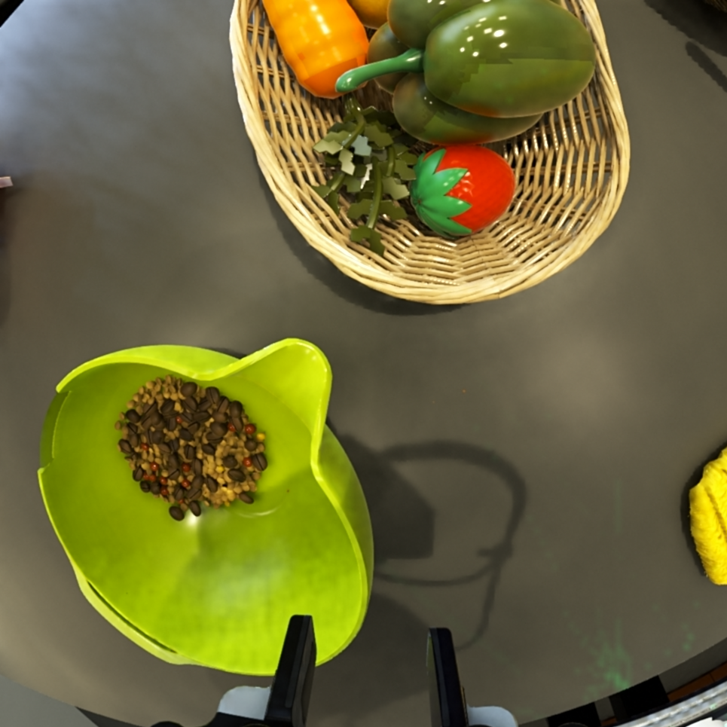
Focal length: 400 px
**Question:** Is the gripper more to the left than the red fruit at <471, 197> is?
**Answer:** yes

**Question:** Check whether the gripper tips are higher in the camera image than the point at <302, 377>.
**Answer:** No.

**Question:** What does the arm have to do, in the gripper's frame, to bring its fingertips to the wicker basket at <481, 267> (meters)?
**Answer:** It's 0.044 meters right, 0.108 meters up and 0.085 meters forward.

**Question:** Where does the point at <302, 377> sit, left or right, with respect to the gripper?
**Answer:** Easy: left.

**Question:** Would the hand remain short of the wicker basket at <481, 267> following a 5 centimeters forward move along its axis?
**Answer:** yes

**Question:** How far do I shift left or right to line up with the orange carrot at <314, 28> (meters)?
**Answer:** Around 0.026 meters left.

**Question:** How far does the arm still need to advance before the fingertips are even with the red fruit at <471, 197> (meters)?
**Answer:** The red fruit at <471, 197> is 0.081 meters ahead.

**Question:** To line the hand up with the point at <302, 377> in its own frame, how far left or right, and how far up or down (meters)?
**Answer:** In gripper coordinates, pointing the fingers straight at the point at <302, 377> calls for a shift of 0.024 meters left and 0.070 meters up.

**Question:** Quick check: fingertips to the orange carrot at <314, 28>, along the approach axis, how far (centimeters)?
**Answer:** 7.3 centimeters from the fingertips.

